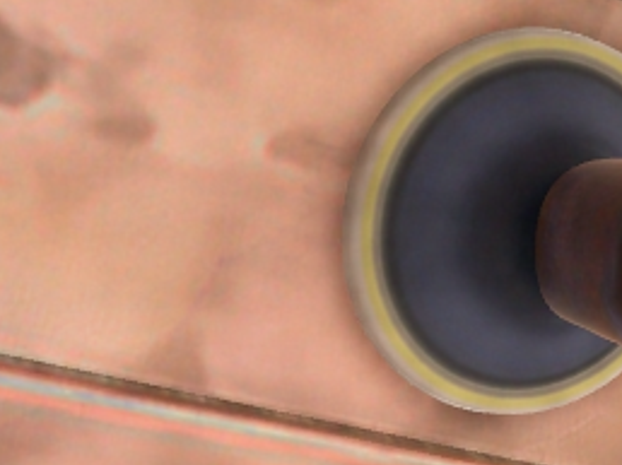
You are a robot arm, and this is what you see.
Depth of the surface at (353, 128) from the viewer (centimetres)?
28 cm
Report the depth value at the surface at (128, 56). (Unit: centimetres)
26 cm
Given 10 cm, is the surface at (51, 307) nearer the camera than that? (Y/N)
N
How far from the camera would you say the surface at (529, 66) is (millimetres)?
292 mm
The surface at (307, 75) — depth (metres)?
0.28 m
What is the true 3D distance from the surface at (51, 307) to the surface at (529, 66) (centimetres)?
13 cm
